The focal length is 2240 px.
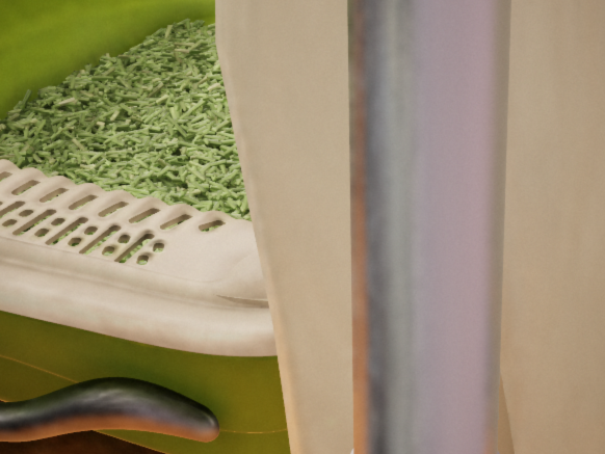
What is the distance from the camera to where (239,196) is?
916 millimetres

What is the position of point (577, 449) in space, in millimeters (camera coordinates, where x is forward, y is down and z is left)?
(604, 60, -74)

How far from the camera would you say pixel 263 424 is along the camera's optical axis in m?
0.767

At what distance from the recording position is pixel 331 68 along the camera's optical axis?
1.917 ft

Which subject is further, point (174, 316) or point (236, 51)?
point (174, 316)

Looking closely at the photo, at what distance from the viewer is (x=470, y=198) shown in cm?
33.3

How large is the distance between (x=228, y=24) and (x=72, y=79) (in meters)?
0.407

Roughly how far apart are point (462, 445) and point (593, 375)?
9.44 inches

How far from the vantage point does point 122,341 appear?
0.734 meters

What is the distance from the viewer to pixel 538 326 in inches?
22.97

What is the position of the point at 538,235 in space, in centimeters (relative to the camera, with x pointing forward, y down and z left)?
(57.0, 0.2, -6.0)

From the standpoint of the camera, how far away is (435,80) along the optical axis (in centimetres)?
32.0

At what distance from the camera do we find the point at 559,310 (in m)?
0.583

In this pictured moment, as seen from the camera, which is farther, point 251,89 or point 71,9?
point 71,9

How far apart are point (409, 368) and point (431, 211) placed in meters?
0.030

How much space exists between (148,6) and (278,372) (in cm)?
34.5

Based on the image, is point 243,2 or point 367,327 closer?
point 367,327
